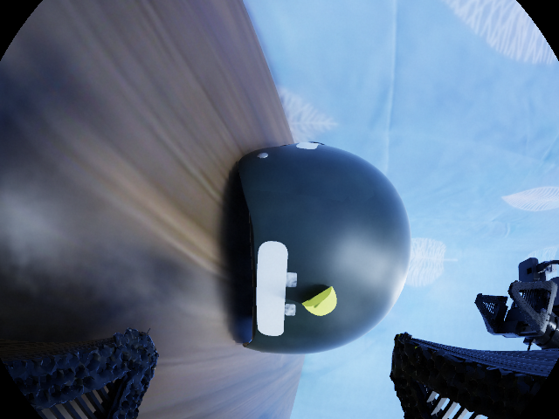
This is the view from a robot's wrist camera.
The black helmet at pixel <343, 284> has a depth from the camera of 11.8 cm.
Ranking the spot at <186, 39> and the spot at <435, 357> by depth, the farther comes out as the spot at <186, 39>.
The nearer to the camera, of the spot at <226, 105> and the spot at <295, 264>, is the spot at <295, 264>.
